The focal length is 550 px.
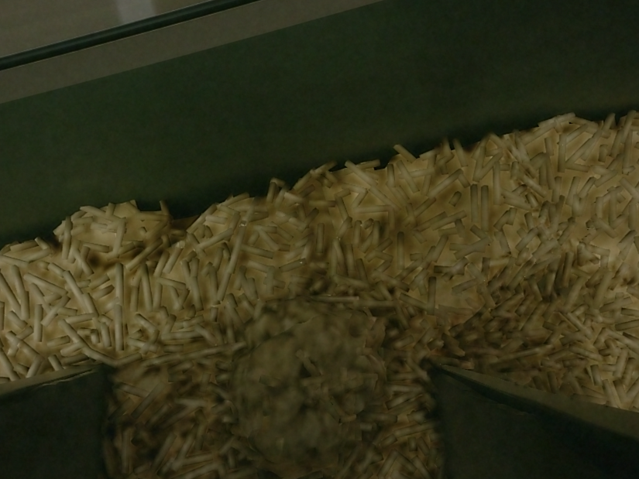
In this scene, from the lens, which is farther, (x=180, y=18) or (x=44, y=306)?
(x=44, y=306)

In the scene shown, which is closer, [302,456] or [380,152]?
[302,456]

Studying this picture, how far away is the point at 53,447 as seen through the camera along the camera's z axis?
0.081 m

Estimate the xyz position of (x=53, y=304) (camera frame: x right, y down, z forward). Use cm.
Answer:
(-5.2, 1.3, 10.7)

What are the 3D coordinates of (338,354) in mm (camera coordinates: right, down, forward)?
(3, 21, 100)

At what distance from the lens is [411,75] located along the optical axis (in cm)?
10.3

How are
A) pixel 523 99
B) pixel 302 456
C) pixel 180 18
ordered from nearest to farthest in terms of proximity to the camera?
pixel 180 18, pixel 302 456, pixel 523 99

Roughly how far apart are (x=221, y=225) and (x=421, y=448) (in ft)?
0.189

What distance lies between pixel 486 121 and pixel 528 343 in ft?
0.156

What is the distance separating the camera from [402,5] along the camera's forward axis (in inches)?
3.61

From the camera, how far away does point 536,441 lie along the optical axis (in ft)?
0.223

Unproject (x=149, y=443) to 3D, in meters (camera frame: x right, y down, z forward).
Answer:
(-0.031, 0.037, 0.100)

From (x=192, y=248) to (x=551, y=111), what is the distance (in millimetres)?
83

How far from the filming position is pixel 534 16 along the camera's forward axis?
0.099m

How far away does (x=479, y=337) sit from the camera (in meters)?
0.114

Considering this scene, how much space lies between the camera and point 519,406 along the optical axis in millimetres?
76

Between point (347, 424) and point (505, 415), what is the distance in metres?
0.032

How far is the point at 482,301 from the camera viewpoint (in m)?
0.114

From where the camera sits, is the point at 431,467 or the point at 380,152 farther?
the point at 380,152

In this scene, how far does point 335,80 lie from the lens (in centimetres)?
10.0

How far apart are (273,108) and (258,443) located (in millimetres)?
59

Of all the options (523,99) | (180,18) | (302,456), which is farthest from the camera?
(523,99)

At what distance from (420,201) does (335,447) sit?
0.176 feet
